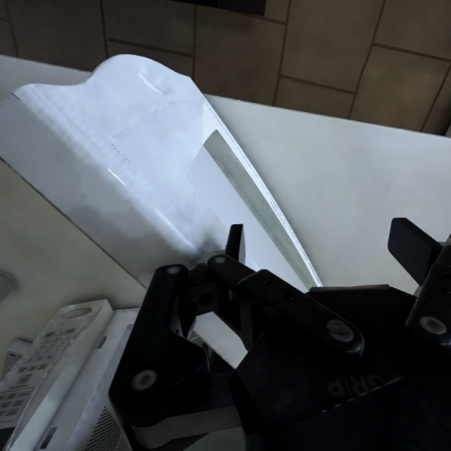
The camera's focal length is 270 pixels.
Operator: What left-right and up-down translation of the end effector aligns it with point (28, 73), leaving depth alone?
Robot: 33.6 cm to the left; 10.3 cm up
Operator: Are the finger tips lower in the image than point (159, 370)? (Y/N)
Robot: N
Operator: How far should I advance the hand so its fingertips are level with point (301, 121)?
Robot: 26.6 cm
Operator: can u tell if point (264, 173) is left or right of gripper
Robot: left
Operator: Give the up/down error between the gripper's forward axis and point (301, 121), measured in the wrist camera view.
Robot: 4.2 cm up
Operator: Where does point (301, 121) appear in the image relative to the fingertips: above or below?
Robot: above
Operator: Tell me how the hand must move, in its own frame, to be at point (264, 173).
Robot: 2.3 cm to the left; 3.5 cm down; 27.3 cm forward
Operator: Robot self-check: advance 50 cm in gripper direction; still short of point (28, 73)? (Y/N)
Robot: N
